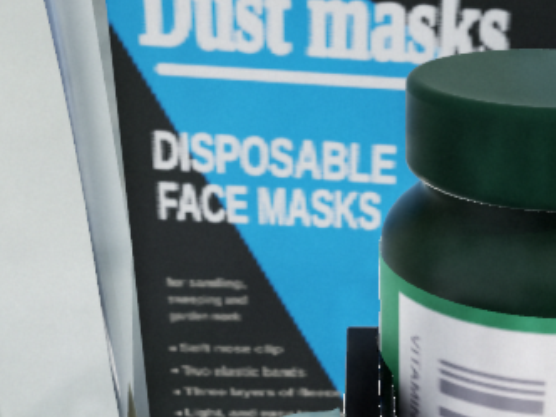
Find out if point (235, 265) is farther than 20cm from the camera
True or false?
True
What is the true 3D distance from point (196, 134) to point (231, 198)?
~1.8cm
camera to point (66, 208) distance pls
It's about 23.3cm away.
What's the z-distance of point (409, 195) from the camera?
It's about 14.7cm away.
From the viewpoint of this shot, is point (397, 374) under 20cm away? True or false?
True
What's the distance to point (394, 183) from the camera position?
Point (394, 183) sits about 24.1cm away.
